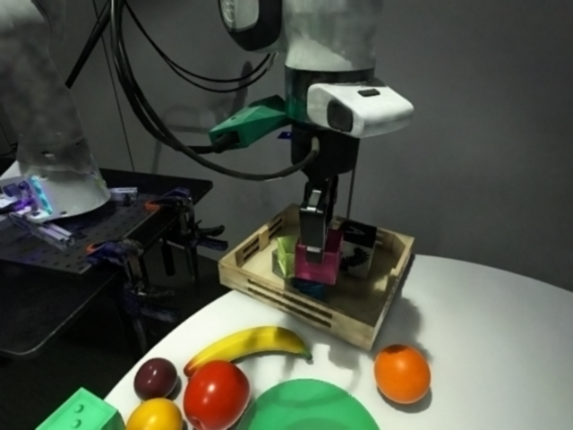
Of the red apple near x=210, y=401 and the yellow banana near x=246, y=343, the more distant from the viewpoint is the yellow banana.
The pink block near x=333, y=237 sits 0.43 m from the camera.
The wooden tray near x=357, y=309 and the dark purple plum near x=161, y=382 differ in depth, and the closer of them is the dark purple plum.
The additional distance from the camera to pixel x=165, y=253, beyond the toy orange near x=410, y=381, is 0.41 m.
